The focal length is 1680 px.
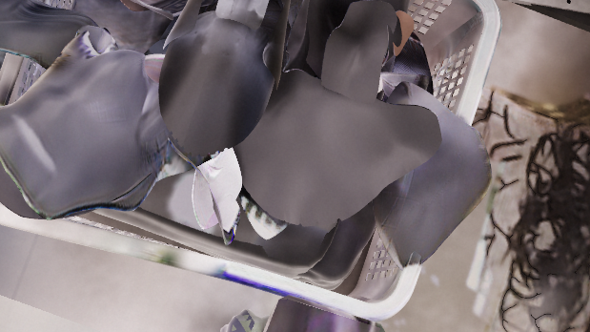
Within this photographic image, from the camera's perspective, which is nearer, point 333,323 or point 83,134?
point 333,323

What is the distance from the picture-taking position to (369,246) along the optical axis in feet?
6.892

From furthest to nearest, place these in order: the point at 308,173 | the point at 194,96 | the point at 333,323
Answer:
the point at 308,173 → the point at 194,96 → the point at 333,323

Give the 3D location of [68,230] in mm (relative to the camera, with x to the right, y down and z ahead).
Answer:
(-246, 70, 1827)

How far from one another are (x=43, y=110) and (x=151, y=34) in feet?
0.784

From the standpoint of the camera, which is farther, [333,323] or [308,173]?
[308,173]

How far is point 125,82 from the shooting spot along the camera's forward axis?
5.661ft

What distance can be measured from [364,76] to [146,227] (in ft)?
1.091

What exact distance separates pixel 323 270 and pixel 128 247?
0.246 m

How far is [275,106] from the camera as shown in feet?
6.042

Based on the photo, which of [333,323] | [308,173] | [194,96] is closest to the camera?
[333,323]

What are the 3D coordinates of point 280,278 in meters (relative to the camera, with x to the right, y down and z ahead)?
(-0.016, 0.122, 1.838)

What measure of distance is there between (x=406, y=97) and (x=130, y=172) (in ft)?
1.098

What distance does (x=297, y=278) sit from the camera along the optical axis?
6.610ft

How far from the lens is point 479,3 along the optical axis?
191.9cm

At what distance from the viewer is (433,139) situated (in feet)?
5.972

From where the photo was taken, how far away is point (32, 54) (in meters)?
1.814

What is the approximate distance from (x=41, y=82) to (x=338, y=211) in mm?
346

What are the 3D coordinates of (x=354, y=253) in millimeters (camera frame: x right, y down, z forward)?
(68, 101, 1947)

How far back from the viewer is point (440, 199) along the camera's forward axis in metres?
1.868

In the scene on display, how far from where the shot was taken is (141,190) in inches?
69.74

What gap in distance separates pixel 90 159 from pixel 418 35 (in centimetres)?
55.1

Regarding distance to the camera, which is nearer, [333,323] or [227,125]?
[333,323]
